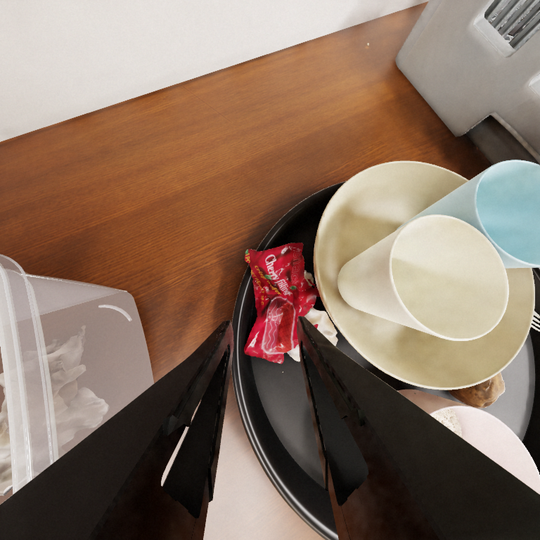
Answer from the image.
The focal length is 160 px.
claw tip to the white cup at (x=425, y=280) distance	148 mm
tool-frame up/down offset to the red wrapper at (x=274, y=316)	Down: 37 mm
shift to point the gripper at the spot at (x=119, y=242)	Left: 160 mm; up: 23 mm
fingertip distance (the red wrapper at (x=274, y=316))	62 mm
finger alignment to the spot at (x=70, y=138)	Left: 232 mm; up: 132 mm
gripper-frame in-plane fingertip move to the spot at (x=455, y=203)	Right: 143 mm; up: 66 mm
